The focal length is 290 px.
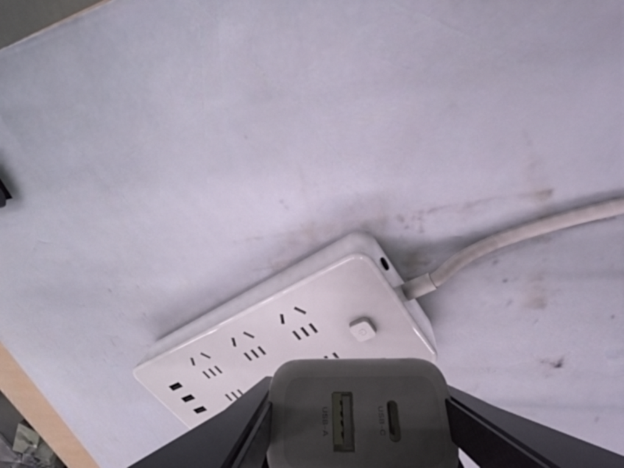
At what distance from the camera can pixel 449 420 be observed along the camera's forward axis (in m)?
0.07

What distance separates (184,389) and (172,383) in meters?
0.01

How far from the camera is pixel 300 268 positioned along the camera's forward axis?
0.18 meters

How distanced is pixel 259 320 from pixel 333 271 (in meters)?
0.06

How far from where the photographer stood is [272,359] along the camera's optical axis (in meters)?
0.19

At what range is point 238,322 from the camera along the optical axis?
184 mm

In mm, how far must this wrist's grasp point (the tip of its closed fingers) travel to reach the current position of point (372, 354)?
78

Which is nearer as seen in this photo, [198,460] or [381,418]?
[198,460]

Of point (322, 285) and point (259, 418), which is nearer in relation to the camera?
point (259, 418)

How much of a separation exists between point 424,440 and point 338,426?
0.82 inches

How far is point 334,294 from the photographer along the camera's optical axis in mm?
162

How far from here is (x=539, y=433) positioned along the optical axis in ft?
0.18

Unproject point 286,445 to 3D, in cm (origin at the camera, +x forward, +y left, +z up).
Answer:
(6.9, 0.6, -5.0)

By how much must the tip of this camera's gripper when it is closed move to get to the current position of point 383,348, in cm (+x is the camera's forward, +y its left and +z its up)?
(6.9, -3.0, -1.0)

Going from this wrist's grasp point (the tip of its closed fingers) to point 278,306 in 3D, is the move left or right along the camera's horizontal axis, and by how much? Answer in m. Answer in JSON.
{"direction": "left", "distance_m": 0.032}

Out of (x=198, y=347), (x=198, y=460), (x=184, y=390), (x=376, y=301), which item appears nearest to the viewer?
(x=198, y=460)

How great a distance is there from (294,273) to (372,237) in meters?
0.05

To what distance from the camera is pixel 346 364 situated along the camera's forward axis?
0.252 ft

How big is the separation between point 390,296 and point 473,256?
0.05 m

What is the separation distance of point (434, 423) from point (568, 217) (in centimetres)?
13.3

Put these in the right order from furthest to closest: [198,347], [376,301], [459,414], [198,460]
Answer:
[198,347] > [376,301] > [459,414] > [198,460]

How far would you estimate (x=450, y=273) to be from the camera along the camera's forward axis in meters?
0.16

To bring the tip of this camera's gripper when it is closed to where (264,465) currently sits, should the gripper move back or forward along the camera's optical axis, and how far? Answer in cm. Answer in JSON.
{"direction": "back", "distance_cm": 2.0}

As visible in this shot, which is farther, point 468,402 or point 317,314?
point 317,314

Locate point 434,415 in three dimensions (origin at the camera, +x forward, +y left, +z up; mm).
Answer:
(72, -30, -45)

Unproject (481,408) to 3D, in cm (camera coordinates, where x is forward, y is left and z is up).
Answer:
(6.8, -3.9, -4.1)

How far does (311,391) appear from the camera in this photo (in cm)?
7.4
